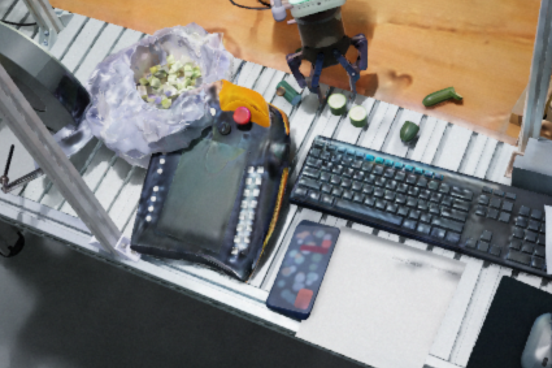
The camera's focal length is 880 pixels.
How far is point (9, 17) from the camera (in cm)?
182.9
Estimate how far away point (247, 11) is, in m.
1.72
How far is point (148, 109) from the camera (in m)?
1.47
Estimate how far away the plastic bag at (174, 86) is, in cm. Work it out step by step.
Physical size ≈ 29.7 cm
Edges: (91, 131), (232, 56)
Apparent size = √((232 − 91)² + (131 − 56)²) = 160 px
Distance from the camera = focal length × physical size / apparent size = 880 × 29.7 / 160 = 163.3 cm
